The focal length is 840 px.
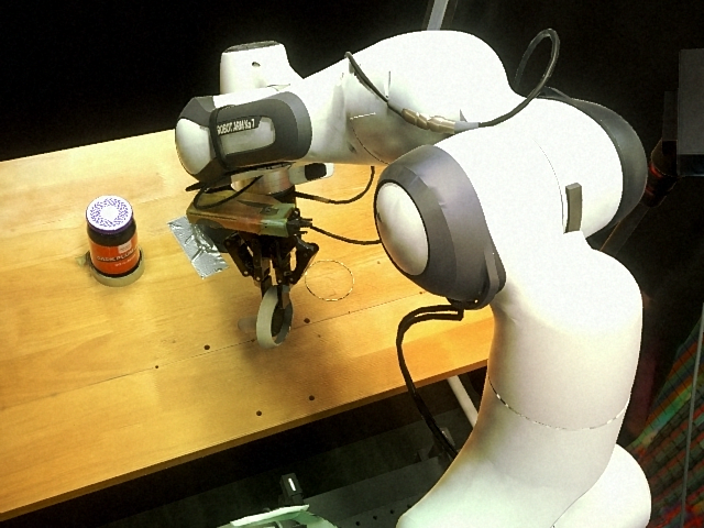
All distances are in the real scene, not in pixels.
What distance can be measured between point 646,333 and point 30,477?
42.18 inches

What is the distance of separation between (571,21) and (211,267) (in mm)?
715

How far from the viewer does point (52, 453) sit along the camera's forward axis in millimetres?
1120

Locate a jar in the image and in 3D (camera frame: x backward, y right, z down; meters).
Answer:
(124, 250), at (-1.229, -0.334, -0.020)

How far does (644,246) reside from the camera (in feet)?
4.610

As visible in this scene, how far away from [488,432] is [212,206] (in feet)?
1.577

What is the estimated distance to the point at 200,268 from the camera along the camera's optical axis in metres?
1.324

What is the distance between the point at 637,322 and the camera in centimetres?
58.2

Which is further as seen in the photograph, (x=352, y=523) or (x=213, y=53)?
(x=213, y=53)

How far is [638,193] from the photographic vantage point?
633 mm

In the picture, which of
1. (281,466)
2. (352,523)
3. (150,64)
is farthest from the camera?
(281,466)

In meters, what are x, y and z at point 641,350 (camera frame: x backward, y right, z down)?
(-1.589, 0.551, 0.164)

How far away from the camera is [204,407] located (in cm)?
119.0

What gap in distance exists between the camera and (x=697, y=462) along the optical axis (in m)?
1.733

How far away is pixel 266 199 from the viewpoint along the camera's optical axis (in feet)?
3.327

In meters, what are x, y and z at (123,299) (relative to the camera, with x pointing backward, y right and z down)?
(-1.272, -0.348, 0.054)

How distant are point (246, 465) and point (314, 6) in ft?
3.574

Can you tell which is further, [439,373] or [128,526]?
[128,526]

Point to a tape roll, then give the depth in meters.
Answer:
[108, 281], 1.268 meters
